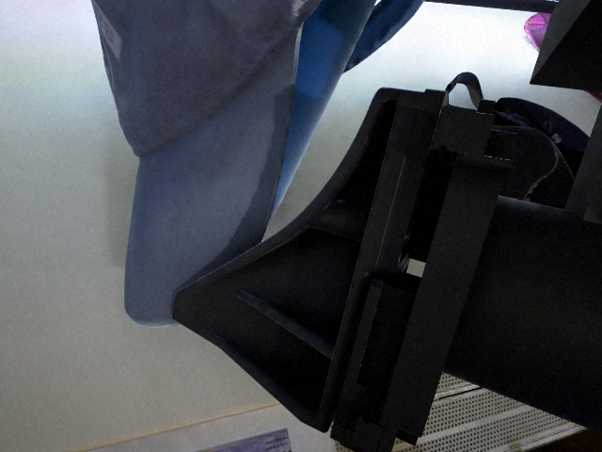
Prompt: delta depth pixel x=141, y=40 vs pixel x=368, y=183?
Response: 0.026 m

Prompt: Say how far pixel x=197, y=206 is from pixel x=280, y=104.
Response: 0.052 m

Prompt: What's the depth of pixel x=280, y=104 in this frame?
Response: 0.142 m

Prompt: What's the range from the camera to pixel x=550, y=24?
Response: 0.138 m

Prompt: how far away is pixel x=278, y=123 from the camera in this shot
Response: 0.142 m

Prompt: Tell me which of pixel x=197, y=206 and pixel x=283, y=240 sits nearer to the lens.
Response: pixel x=283, y=240

Prompt: Determine the distance from pixel x=278, y=123 to pixel x=368, y=183.
Response: 0.045 m

